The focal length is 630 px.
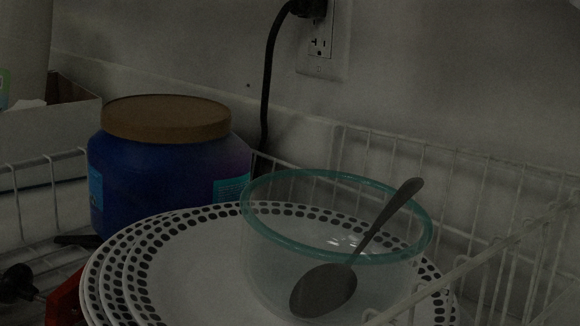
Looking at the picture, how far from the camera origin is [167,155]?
0.668 metres

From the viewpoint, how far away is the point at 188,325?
1.460 ft

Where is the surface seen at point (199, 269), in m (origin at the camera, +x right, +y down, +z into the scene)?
(-0.075, 0.088, 0.522)

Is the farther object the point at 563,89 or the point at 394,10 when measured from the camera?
the point at 394,10

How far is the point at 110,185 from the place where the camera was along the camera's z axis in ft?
2.260

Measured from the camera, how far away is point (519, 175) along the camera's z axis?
0.608m

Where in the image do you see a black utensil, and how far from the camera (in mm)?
[79, 241], 735 mm

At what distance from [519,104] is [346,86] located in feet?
0.664

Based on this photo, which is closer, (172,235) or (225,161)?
(172,235)

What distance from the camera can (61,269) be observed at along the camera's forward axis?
0.695m

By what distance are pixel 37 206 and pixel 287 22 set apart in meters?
0.415

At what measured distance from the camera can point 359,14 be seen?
2.288 ft

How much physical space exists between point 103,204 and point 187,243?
206mm

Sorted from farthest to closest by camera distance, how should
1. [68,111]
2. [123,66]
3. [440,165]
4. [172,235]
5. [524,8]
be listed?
1. [123,66]
2. [68,111]
3. [440,165]
4. [524,8]
5. [172,235]

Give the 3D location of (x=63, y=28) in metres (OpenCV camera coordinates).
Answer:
(-0.388, -0.231, 1.079)

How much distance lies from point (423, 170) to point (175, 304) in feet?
1.062

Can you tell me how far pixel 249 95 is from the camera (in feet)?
2.740

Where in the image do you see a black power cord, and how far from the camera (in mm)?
(266, 88), 728 mm

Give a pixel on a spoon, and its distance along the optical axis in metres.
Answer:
[409,185], 0.523 metres

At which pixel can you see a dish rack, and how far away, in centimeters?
(486, 253), 36.6 centimeters

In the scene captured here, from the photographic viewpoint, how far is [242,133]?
33.02 inches
